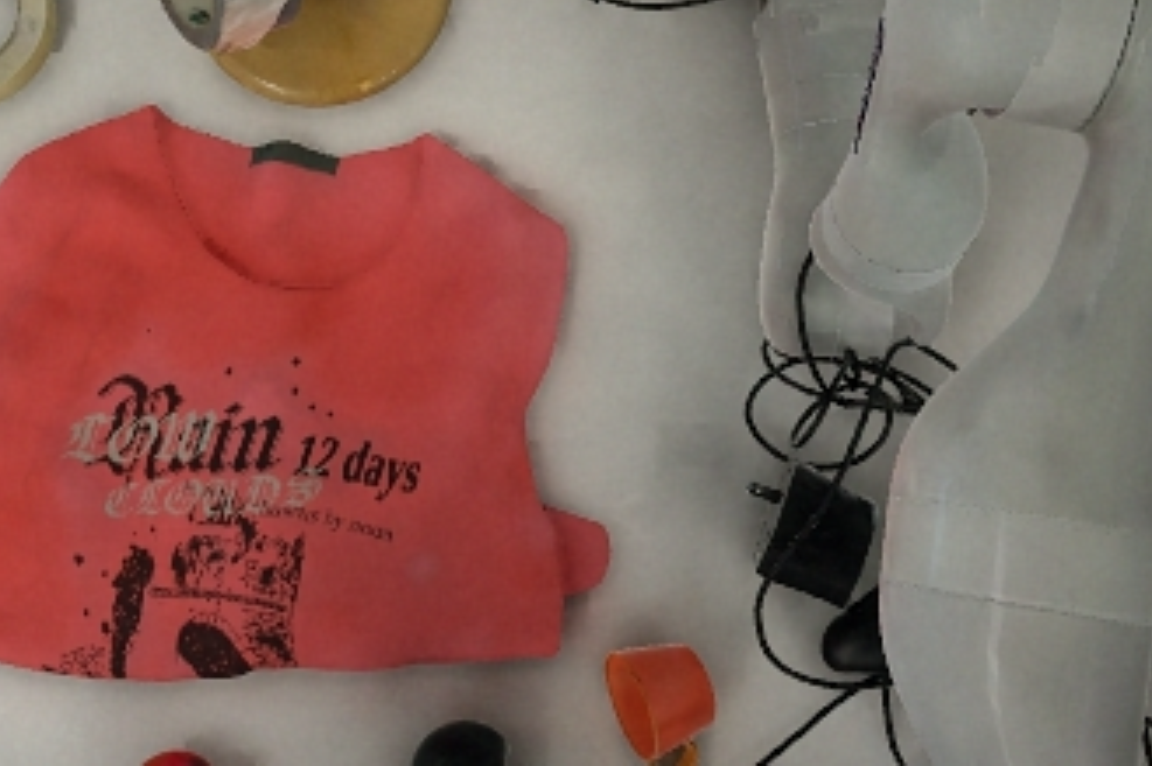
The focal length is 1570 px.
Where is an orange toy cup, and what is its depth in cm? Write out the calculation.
Position in the image: (677, 701)
Edge pixels: (660, 647), (660, 755)
Size in pixels = 755 − 647 = 108 px
Real size ≈ 5.5 cm
Distance = focal length × real size / size in pixels = 1570 × 5.5 / 108 = 80.0 cm
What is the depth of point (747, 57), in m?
0.966
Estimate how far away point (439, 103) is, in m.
0.967
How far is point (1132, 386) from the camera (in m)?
0.536
